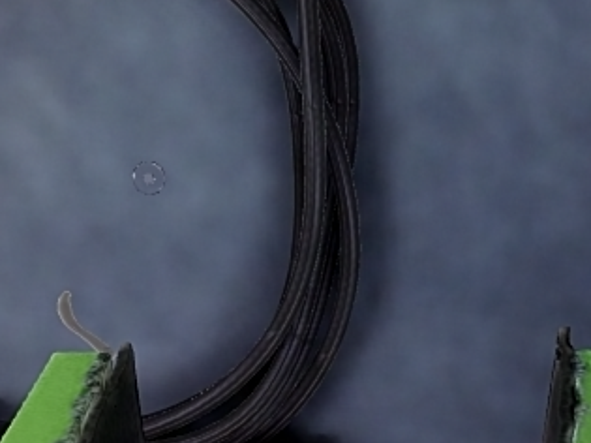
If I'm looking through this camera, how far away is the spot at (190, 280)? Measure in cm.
Around 27.4 cm.
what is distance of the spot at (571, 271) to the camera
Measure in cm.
Close to 26.2 cm.
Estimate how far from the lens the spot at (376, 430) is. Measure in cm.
Around 27.4 cm.
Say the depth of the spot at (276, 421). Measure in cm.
Depth: 26.6 cm.
